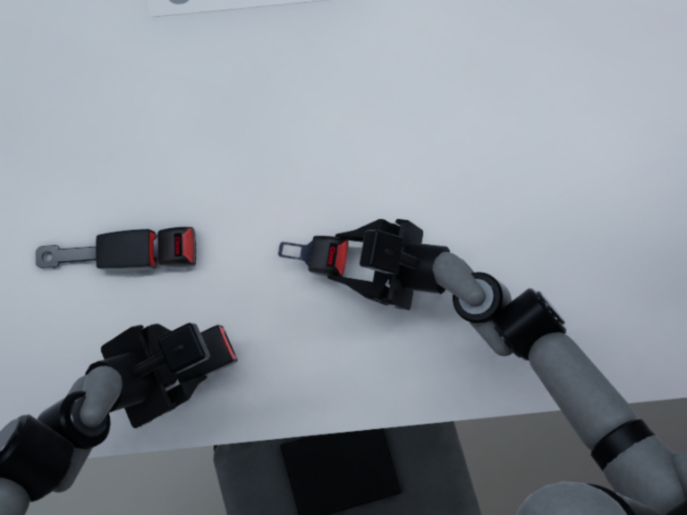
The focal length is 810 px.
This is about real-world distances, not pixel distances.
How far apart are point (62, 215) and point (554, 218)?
0.65 meters

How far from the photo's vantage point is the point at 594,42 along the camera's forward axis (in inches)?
43.07

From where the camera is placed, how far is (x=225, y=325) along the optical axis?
1.04m

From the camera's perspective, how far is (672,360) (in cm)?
103.0

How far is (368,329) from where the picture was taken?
1041 mm

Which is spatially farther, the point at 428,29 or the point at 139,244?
the point at 428,29

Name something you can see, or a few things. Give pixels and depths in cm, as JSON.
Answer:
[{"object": "black buckle receiver", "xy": [106, 252], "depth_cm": 103.3}, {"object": "black buckle tongue clip", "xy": [329, 249], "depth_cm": 100.7}]

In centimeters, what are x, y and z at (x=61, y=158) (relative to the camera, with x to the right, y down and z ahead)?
(-37.6, -13.2, 108.0)

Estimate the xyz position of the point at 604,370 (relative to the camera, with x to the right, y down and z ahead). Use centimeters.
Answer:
(33.1, 14.4, 102.9)

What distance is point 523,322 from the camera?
2.873 feet

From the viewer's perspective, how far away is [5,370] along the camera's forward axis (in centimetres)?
103.9

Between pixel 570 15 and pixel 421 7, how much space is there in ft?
0.66

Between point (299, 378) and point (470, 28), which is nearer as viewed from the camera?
point (299, 378)

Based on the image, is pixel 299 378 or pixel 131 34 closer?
pixel 299 378

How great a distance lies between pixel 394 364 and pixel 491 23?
1.568 feet

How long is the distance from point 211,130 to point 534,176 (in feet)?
1.42

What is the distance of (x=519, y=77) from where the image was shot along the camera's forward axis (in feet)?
3.57

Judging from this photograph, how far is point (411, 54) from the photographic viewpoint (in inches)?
43.10
